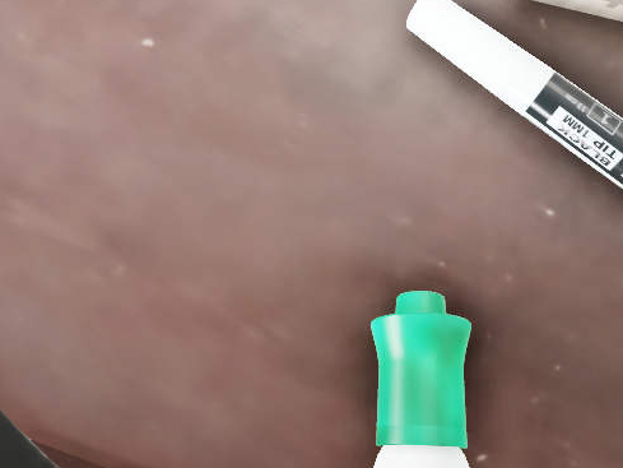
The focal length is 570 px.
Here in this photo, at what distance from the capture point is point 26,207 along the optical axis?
123 millimetres

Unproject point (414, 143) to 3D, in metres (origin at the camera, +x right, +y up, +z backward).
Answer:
(0.021, 0.018, -0.116)

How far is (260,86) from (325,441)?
73mm

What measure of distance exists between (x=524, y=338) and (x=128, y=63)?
0.10m

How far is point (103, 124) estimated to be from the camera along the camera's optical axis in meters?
0.12

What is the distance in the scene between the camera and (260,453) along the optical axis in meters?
0.11

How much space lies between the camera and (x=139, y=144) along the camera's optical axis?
12.2cm

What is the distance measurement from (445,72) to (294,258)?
0.05m

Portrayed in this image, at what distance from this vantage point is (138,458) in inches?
4.57

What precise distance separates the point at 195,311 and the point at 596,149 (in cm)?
8.4

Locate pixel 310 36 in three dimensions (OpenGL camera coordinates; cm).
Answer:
(0.0, 4.1, -12.0)

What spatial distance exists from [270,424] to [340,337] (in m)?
0.02

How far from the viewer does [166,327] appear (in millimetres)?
118

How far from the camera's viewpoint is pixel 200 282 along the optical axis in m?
0.12

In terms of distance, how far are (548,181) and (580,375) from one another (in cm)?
3.9

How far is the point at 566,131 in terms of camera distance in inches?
4.14

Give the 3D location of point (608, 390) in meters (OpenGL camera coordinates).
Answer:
(0.059, -0.031, -0.108)

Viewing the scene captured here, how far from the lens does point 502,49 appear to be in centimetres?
10.6
